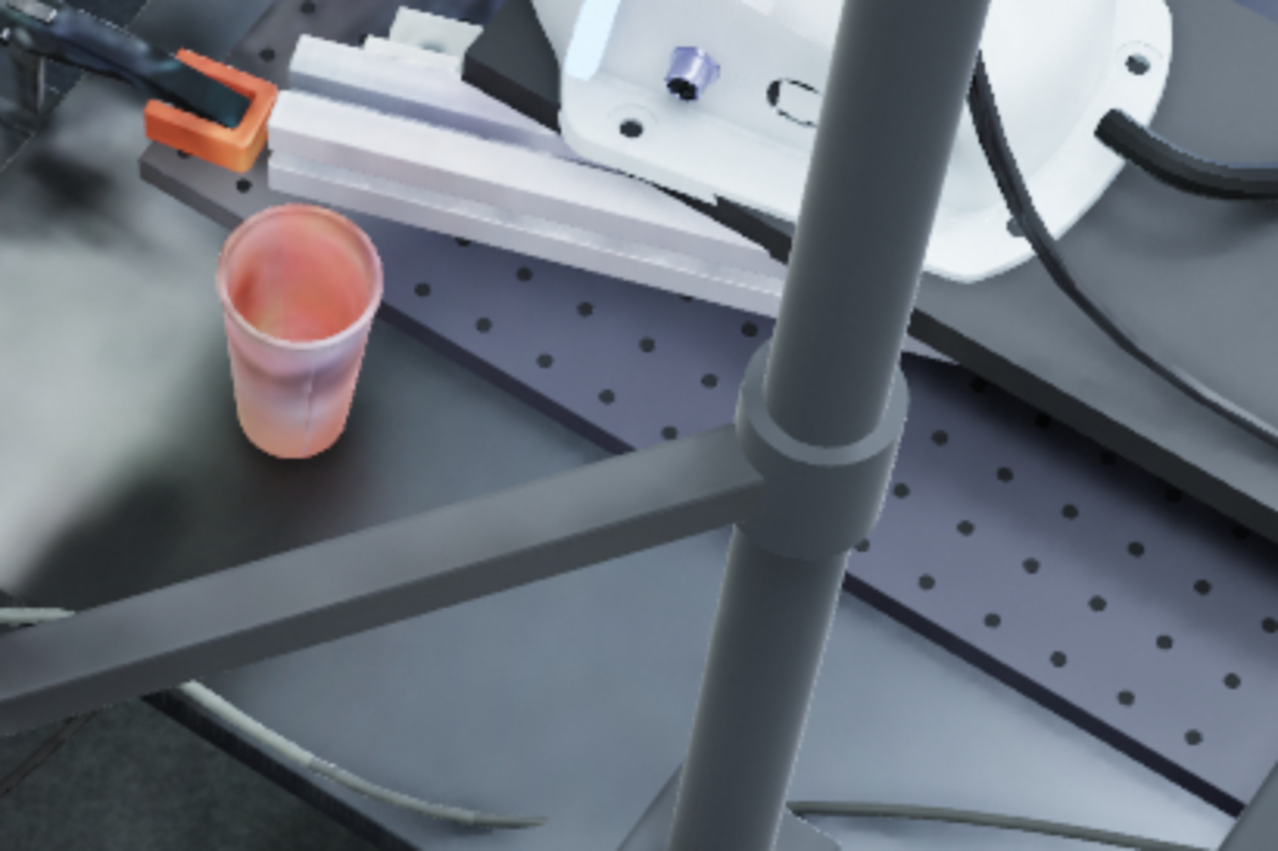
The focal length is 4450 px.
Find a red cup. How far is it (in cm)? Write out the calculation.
Pixel: (300, 260)
Opposite edges: (228, 331), (367, 331)
Span in the image = 367 - 228 = 139 px
Real span ≈ 4.6 cm
Distance from the camera = focal length × real span / span in the image = 4450 × 4.6 / 139 = 147.3 cm
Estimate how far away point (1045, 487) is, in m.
1.502
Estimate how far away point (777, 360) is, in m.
1.148
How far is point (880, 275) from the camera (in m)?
1.093
